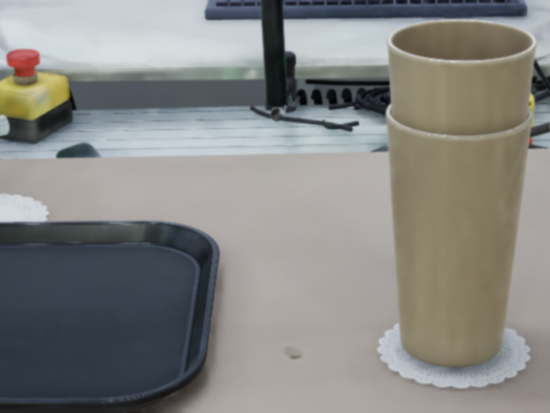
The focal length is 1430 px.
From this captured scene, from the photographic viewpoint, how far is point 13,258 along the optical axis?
1.06 m

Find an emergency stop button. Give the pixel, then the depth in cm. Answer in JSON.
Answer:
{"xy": [36, 113], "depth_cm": 169.2}

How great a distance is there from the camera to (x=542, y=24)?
1.90 meters

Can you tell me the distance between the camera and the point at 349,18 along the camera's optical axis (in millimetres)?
1949

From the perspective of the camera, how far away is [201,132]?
5.673ft

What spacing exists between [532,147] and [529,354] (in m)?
0.61

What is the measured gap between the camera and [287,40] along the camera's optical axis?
186.1 centimetres

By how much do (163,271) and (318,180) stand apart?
8.38 inches

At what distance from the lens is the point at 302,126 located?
5.712 ft

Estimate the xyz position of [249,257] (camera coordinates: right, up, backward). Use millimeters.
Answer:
(-19, -38, -1067)

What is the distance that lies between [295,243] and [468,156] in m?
0.28

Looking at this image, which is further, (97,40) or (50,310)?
(97,40)

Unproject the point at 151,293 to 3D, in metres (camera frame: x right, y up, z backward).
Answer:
(-0.087, -0.062, -1.007)

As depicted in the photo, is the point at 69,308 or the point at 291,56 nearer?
the point at 69,308

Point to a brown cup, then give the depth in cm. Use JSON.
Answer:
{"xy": [456, 68], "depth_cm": 81.5}

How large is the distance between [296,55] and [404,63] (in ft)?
3.19

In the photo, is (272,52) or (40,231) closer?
(40,231)

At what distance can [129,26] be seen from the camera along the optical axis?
1939 millimetres

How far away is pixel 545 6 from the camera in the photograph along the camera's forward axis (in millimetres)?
1985
